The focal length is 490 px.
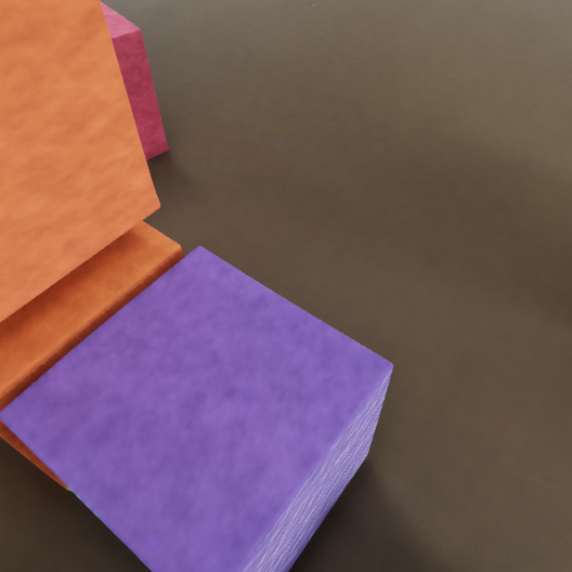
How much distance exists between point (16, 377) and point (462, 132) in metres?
0.243

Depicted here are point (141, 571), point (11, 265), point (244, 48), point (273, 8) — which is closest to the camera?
point (11, 265)

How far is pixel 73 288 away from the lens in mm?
127

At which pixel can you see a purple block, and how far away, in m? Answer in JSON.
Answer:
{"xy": [186, 454], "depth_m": 0.099}

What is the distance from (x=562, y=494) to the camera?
149mm

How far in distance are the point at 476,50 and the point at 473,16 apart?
0.049 m

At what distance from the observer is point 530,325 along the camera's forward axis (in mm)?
188

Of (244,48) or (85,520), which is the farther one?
(244,48)

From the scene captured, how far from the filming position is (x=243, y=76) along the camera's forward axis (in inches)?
12.10

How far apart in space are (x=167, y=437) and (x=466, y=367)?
0.389ft

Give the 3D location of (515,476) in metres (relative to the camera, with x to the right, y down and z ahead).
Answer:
(0.073, 0.061, 0.153)

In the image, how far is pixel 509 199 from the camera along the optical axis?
0.762ft

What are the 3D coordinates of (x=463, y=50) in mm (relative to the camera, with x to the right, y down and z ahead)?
(117, -155, 321)

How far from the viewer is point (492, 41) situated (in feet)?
1.074

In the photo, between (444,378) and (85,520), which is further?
(444,378)

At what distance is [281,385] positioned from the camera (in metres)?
0.108

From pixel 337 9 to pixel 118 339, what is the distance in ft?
1.101

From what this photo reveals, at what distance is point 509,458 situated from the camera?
157mm
